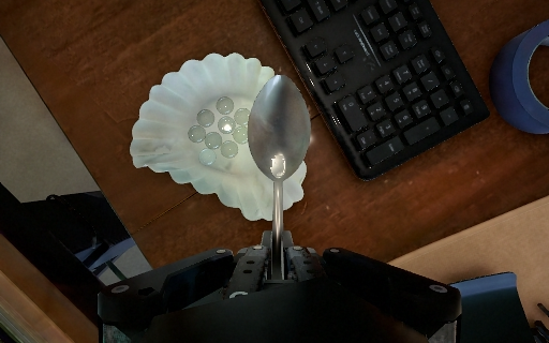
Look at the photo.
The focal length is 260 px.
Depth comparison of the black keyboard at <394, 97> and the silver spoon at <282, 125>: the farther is the black keyboard.
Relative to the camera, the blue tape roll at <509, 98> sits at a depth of 255 millimetres.
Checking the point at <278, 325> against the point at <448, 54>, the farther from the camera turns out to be the point at <448, 54>.
